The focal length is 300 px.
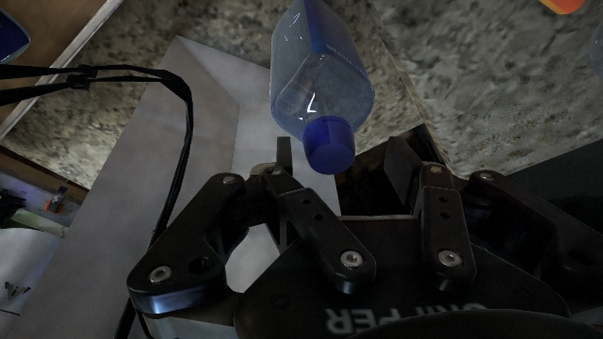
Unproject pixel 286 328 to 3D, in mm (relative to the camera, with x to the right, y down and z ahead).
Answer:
(-3, 35, 66)

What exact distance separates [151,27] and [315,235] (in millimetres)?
296

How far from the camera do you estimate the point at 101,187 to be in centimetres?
15.7

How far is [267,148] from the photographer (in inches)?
9.21

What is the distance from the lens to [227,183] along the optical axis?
0.12 metres

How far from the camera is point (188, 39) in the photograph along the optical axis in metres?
0.30

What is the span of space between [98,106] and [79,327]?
1.008 ft

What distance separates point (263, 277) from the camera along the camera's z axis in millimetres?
79

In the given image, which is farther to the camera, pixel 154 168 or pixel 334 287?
pixel 154 168

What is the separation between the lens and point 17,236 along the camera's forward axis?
1.853 feet

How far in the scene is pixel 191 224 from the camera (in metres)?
0.09

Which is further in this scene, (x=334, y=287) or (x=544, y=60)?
(x=544, y=60)

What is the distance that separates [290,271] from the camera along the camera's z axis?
81 mm

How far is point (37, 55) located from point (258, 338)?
14.77 inches

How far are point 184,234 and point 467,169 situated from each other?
271 mm

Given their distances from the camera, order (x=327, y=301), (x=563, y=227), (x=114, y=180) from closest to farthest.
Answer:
1. (x=327, y=301)
2. (x=563, y=227)
3. (x=114, y=180)

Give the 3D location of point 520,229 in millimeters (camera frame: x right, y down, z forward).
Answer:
(77, 21, 106)
